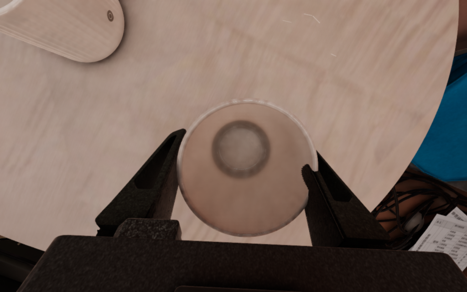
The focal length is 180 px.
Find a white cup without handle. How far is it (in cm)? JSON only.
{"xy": [222, 164], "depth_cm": 19.1}
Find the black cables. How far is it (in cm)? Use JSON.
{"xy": [446, 197], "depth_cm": 51.0}
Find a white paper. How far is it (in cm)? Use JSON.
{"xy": [460, 216], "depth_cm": 47.1}
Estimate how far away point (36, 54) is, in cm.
20.8
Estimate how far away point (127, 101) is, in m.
0.214
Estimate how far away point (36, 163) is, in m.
0.222
